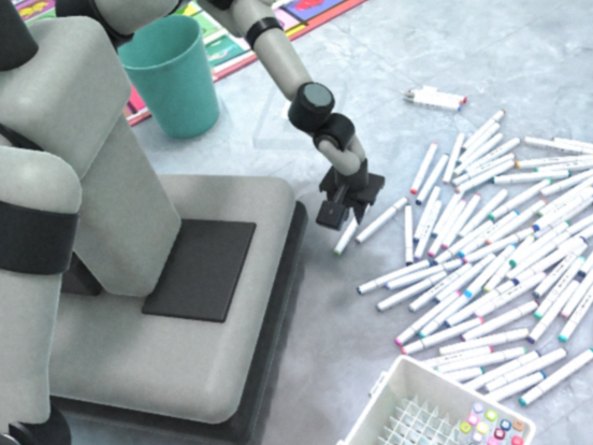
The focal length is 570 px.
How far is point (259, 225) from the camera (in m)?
1.003
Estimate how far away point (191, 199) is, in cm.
108.0
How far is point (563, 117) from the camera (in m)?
1.273
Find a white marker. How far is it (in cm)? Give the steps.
Location: (431, 339)
Edges: (422, 343), (483, 320)
Apparent span = √((483 − 422)² + (343 − 320)²) = 65 px
Actual span ≈ 11.5 cm
Distance from the camera = focal length × actual span / apparent span = 570 × 11.5 / 65 = 100.8 cm
